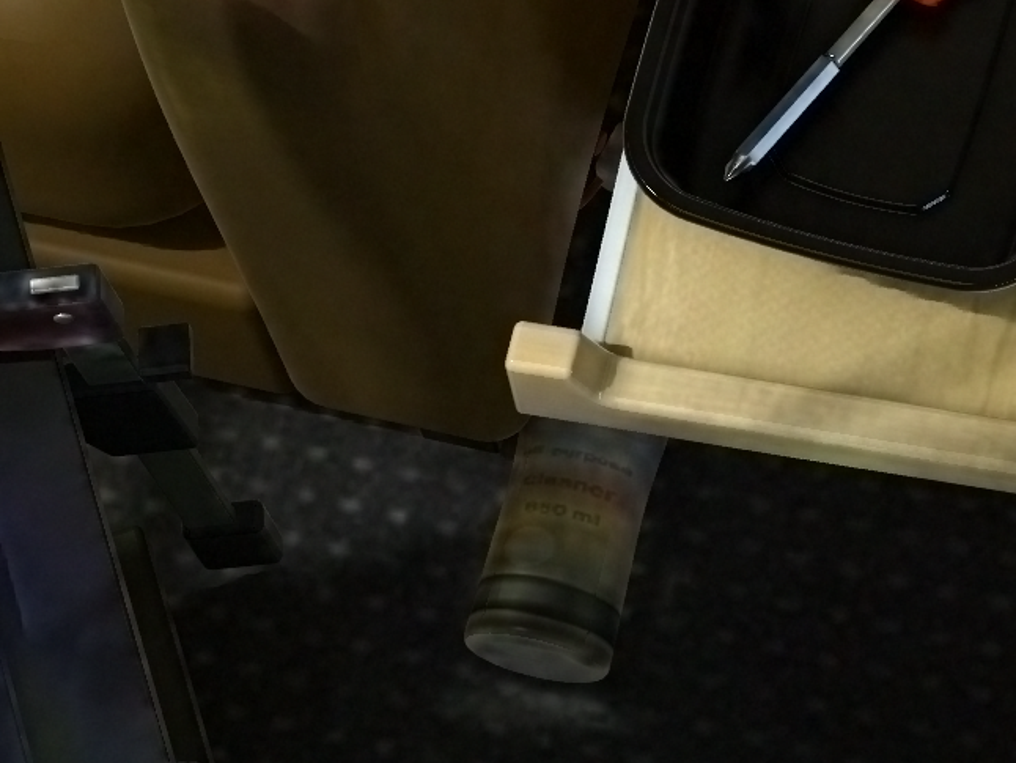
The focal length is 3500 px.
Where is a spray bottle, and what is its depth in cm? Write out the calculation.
Position in the image: (530, 568)
Edge pixels: (495, 530), (632, 565)
Size in pixels = √((632 − 495)² + (565 − 530)²) = 141 px
True size ≈ 7.4 cm
Depth = focal length × true size / size in pixels = 3500 × 7.4 / 141 = 183.7 cm
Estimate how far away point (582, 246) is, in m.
1.97
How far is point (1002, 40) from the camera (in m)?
1.20
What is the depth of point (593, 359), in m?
1.17
